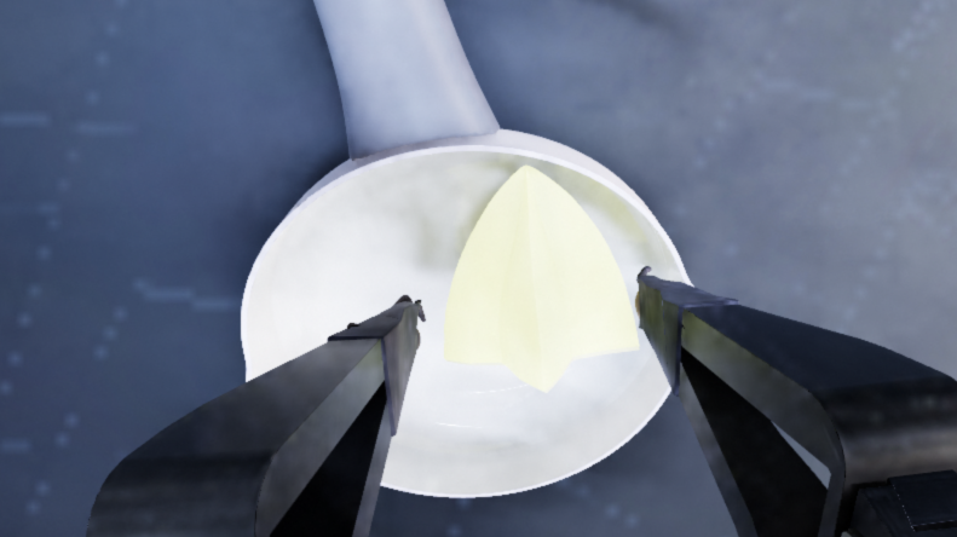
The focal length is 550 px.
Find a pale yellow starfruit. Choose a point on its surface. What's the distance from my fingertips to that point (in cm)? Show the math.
Where the fingertips would meet: pixel (529, 297), depth ≈ 14.5 cm
Pale yellow starfruit: pixel (512, 261), depth ≈ 13.7 cm
Ahead = object depth − fingertip depth = 13.7 − 14.5 = -0.8 cm
Right of the fingertips ≈ -0.4 cm
Down from the fingertips ≈ -1.0 cm
Total distance = √(ahead² + right² + down²) = √((-0.8)² + (-0.4)² + (-1.0)²) = 1.3 cm
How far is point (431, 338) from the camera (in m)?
0.177
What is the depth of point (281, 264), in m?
0.149
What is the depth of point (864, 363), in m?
0.082
